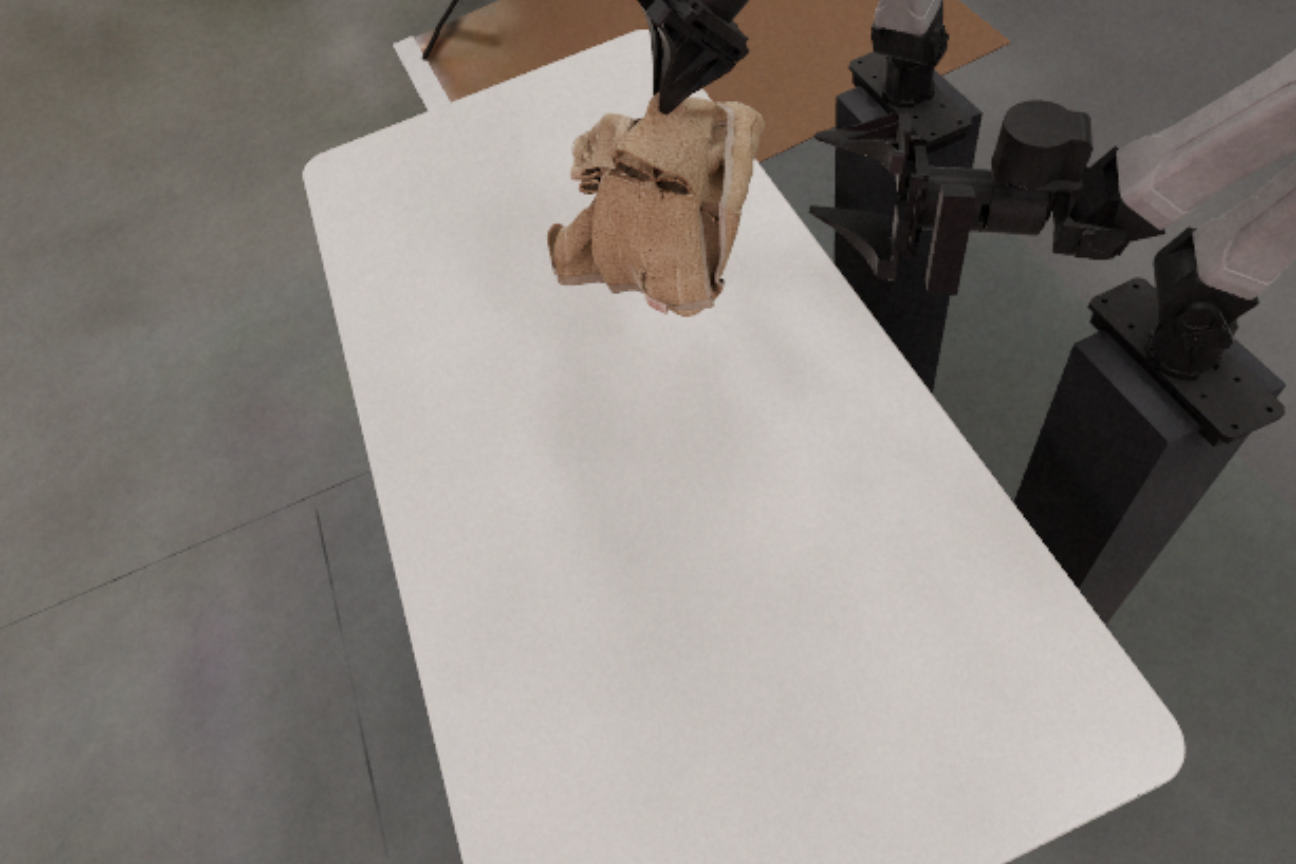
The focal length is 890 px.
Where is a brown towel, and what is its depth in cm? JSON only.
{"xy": [679, 167], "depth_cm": 81.4}
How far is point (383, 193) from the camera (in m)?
1.303
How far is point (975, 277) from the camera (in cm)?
200.2
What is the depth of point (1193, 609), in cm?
152.4
